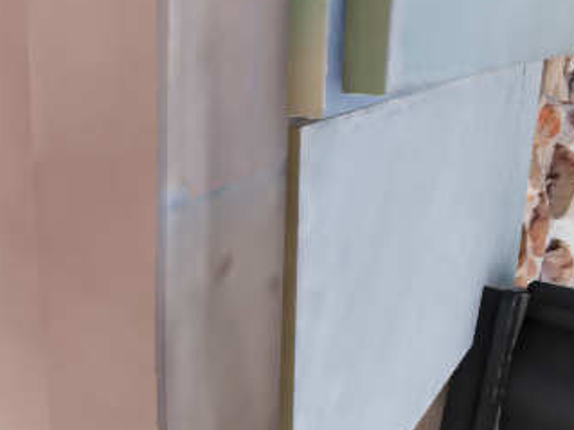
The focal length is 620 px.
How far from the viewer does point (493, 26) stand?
0.14 m

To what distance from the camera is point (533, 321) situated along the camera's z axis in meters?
0.24

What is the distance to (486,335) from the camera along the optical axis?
240mm

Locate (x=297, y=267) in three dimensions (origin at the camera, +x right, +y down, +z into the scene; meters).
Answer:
(0.001, 0.009, 0.110)

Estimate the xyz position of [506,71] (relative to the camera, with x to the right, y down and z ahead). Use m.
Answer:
(0.069, -0.048, 0.216)

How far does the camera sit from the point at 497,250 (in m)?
0.25

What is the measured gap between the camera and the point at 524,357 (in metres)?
0.24

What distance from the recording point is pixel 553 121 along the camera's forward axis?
0.67 meters

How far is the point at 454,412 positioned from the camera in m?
0.24

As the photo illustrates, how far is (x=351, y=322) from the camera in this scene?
0.445ft
